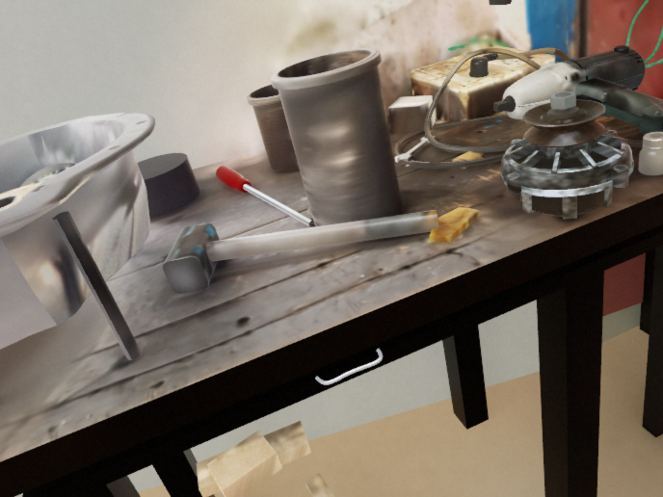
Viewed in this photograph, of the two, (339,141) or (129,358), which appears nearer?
(129,358)

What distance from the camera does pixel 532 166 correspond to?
52.5 cm

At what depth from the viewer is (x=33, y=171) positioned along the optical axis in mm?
634

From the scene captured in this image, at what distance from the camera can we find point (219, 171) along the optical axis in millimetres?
846

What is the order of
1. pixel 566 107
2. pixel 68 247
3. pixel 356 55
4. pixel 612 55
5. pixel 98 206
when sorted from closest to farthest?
pixel 68 247 < pixel 98 206 < pixel 566 107 < pixel 356 55 < pixel 612 55

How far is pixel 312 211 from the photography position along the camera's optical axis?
0.64 metres

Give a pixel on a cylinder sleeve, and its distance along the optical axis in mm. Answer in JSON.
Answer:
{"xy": [351, 132], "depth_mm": 556}

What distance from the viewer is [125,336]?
481mm

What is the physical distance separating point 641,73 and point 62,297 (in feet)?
2.67

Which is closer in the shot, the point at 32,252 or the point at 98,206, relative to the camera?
the point at 32,252

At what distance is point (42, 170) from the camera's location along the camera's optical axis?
61.2 centimetres

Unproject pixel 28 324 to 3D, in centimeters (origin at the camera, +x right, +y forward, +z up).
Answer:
(-24.4, 42.5, -6.1)

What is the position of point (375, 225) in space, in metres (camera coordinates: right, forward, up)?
(0.047, 0.567, 0.024)

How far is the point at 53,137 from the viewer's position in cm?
63.1

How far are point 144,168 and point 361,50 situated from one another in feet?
1.36

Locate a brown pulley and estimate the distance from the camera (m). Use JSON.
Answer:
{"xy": [576, 121], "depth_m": 0.500}

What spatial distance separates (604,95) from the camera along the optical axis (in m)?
0.70

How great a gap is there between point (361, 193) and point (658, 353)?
79.7 centimetres

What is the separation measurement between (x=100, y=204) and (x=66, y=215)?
0.05 metres

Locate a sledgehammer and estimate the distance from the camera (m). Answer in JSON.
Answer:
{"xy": [193, 248], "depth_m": 0.573}
